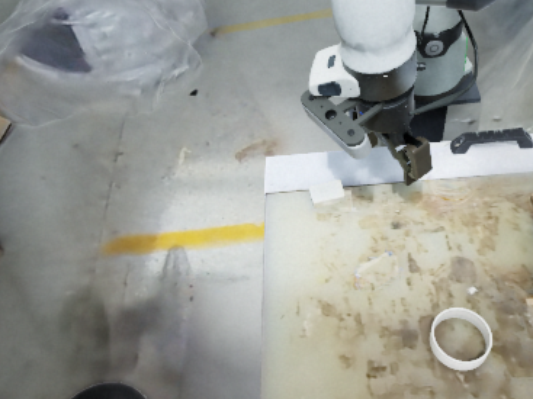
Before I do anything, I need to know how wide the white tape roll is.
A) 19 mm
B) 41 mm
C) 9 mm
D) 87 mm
D) 87 mm
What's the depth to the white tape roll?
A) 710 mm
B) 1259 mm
A) 710 mm
